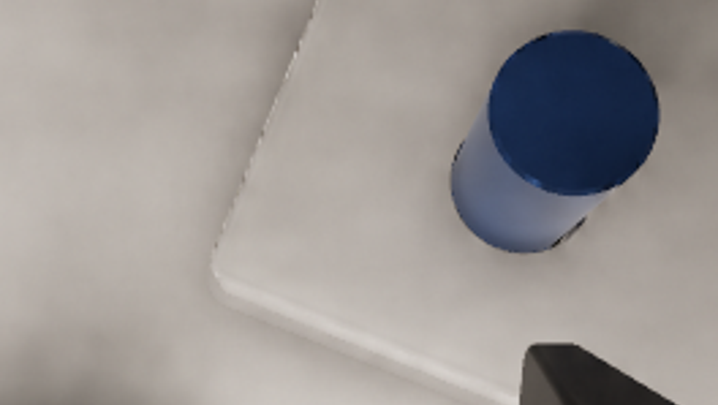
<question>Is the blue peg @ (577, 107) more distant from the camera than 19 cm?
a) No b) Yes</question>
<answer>a) No</answer>
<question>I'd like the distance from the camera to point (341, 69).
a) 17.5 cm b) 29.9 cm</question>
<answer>a) 17.5 cm</answer>
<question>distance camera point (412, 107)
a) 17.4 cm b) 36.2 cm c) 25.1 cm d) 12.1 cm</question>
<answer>a) 17.4 cm</answer>
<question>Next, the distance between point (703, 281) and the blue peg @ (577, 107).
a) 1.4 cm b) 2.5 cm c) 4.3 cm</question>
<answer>c) 4.3 cm</answer>
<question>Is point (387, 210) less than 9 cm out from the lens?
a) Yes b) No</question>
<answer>b) No</answer>
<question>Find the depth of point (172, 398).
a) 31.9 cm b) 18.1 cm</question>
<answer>b) 18.1 cm</answer>
